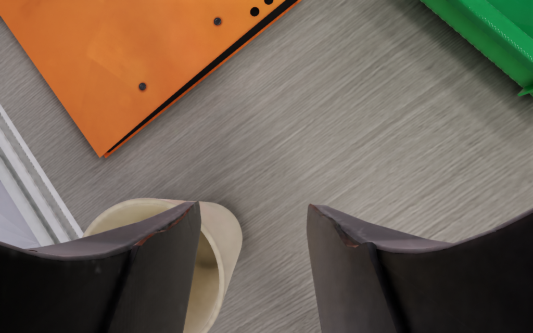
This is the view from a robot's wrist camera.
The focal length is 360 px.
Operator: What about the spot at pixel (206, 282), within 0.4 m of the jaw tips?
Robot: yes
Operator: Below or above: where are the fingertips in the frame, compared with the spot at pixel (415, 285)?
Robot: above
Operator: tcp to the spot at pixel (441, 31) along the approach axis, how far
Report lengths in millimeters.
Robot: 222 mm
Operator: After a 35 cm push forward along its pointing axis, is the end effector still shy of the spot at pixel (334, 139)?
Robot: no
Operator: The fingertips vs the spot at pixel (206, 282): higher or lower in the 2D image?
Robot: higher
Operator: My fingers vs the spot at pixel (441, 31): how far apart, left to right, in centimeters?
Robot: 15.1 cm to the right
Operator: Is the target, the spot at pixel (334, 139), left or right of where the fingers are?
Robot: right
